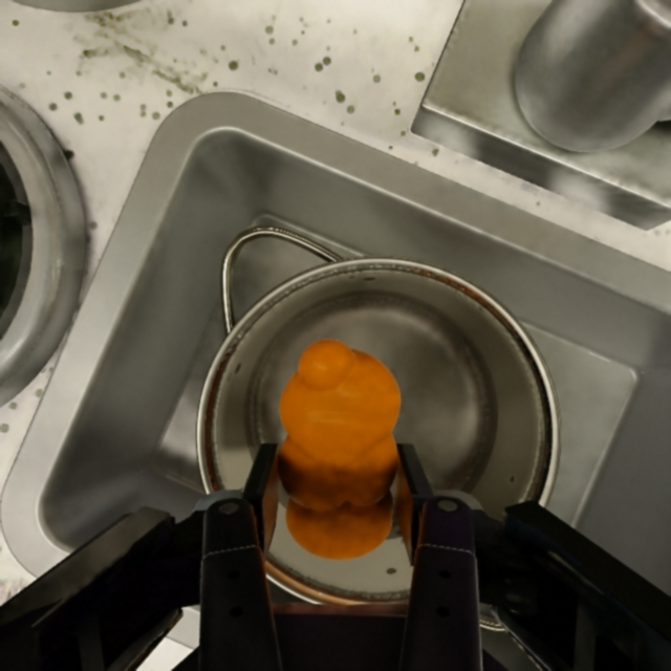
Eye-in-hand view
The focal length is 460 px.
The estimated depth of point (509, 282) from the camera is 7.4 inches.
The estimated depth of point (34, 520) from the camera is 6.3 inches.
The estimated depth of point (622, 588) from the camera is 3.4 inches.
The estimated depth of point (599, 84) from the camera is 4.4 inches.
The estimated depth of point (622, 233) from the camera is 6.3 inches.
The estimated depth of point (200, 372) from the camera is 9.0 inches.
